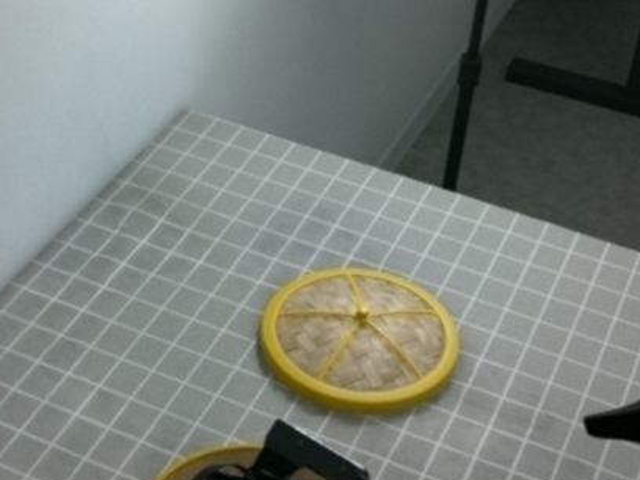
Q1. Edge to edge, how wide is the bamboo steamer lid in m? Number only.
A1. 0.22

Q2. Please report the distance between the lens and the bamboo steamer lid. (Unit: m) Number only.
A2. 1.48

